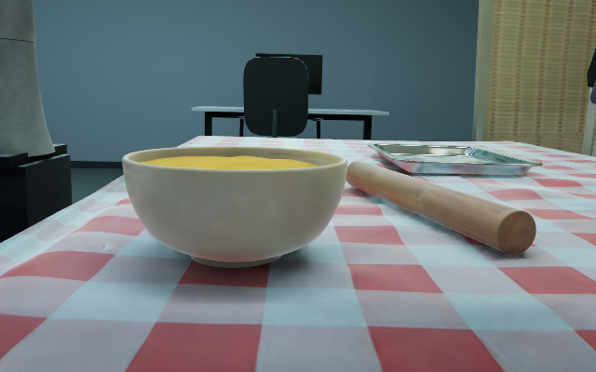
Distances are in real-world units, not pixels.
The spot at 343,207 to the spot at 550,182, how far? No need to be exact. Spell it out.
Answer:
Twenty-eight centimetres.
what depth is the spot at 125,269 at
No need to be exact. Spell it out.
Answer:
Twenty-six centimetres.
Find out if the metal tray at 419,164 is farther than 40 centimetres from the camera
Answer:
Yes.
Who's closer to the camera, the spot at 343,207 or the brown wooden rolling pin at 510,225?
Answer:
The brown wooden rolling pin at 510,225.
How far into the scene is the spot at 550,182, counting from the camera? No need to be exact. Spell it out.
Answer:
Fifty-eight centimetres.
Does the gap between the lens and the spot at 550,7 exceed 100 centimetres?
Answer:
Yes.
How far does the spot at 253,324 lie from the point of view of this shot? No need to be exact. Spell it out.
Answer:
Twenty-one centimetres.
